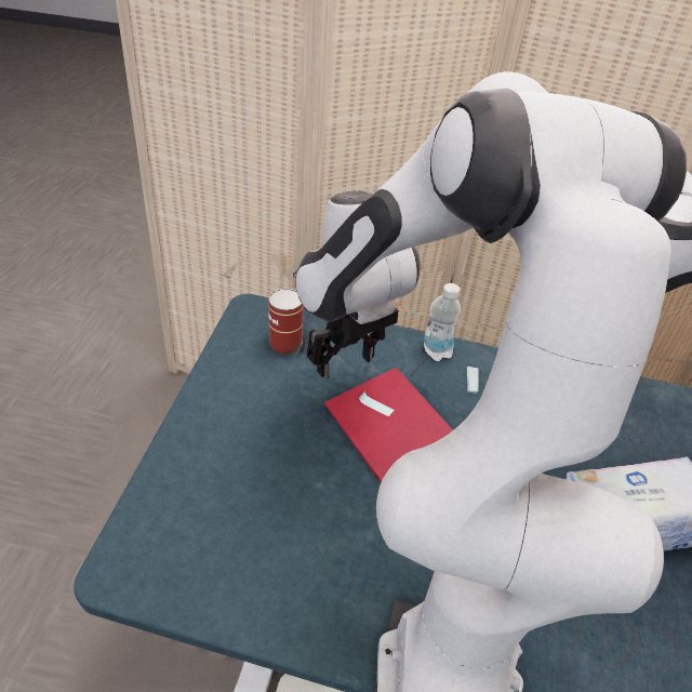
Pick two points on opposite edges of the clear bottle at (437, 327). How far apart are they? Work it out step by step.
Physical size ≈ 5.3 cm
Endpoints: (427, 325), (453, 330)
Size in pixels = √((453 − 427)² + (330 − 325)²) = 26 px
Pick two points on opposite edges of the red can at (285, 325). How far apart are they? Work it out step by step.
Physical size ≈ 12.7 cm
Endpoints: (285, 288), (285, 353)
Size in pixels = 353 − 288 = 65 px
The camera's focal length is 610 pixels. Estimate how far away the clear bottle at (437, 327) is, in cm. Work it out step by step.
Distance = focal length × physical size / size in pixels = 610 × 5.3 / 26 = 124.3 cm
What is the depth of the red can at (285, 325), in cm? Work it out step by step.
Distance = focal length × physical size / size in pixels = 610 × 12.7 / 65 = 119.2 cm
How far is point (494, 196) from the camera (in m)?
0.46
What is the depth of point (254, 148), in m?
1.48
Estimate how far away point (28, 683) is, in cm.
141.7
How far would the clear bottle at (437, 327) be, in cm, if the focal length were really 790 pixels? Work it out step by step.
Distance = focal length × physical size / size in pixels = 790 × 5.3 / 26 = 161.0 cm
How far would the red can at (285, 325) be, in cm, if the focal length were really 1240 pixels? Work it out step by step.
Distance = focal length × physical size / size in pixels = 1240 × 12.7 / 65 = 242.3 cm
